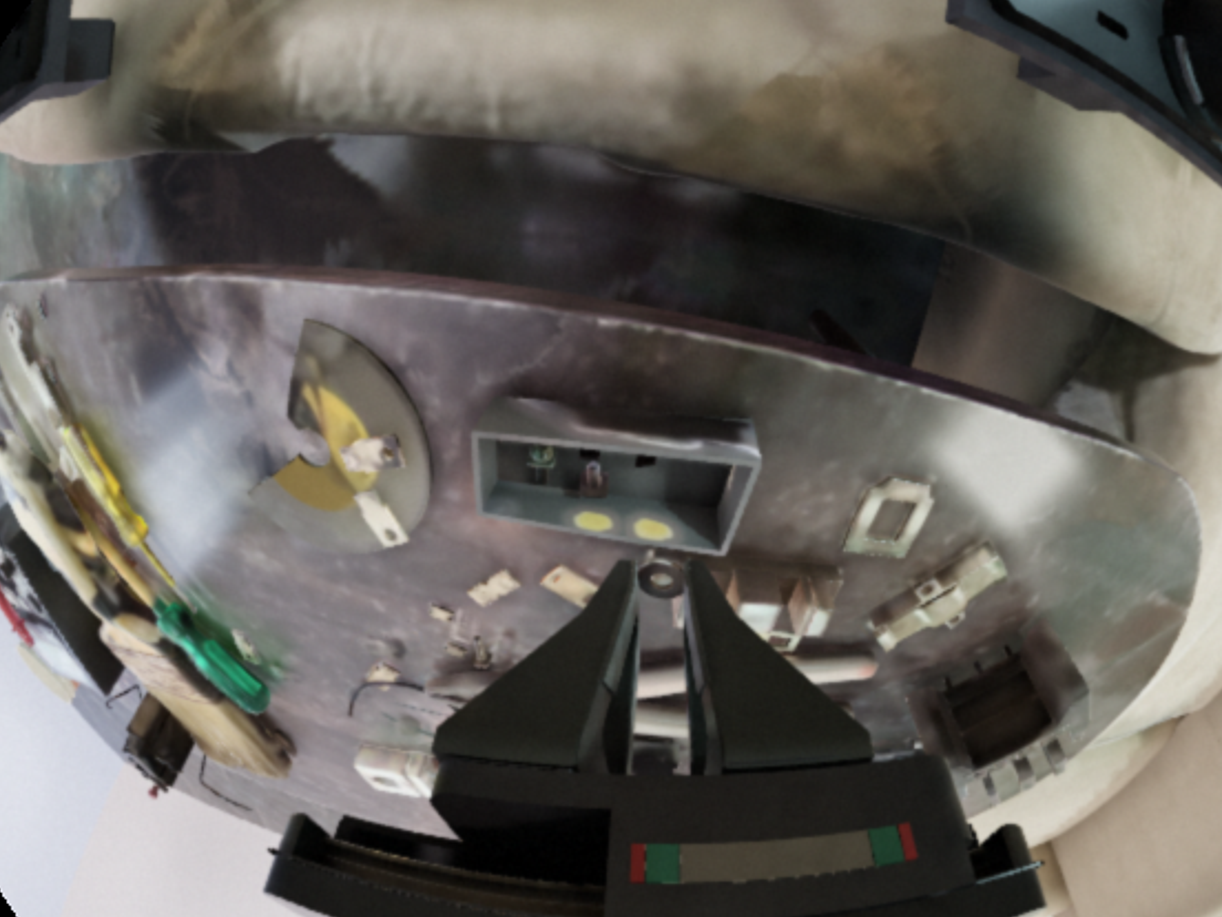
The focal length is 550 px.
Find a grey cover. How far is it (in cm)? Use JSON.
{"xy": [676, 495], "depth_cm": 18.6}
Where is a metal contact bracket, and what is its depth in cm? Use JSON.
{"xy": [968, 568], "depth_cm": 20.6}
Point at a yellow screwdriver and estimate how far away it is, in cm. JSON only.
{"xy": [98, 470], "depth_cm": 16.4}
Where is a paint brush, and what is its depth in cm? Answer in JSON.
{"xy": [184, 683], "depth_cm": 22.9}
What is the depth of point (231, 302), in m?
0.14
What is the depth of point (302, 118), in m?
0.24
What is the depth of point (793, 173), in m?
0.28
